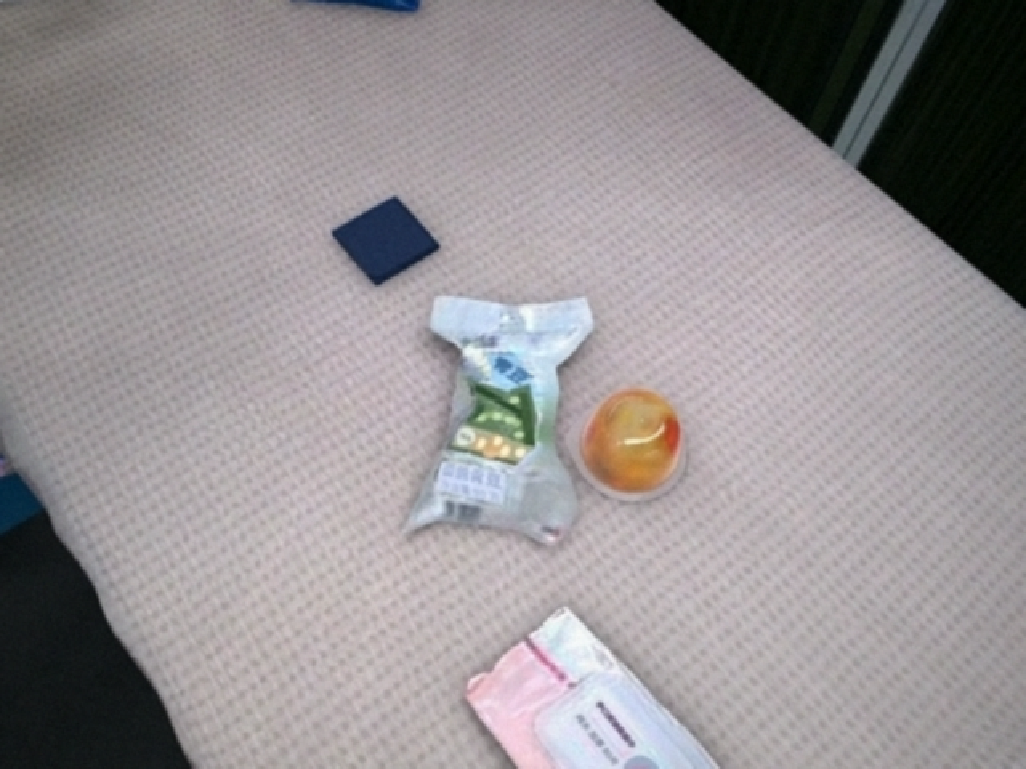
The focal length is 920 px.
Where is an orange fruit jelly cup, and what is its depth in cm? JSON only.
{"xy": [640, 450], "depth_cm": 64.1}
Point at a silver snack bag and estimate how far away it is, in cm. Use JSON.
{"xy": [494, 487], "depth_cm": 65.0}
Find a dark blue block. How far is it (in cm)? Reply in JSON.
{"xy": [391, 247], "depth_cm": 75.8}
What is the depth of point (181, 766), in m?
1.100
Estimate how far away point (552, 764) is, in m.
0.565
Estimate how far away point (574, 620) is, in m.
0.619
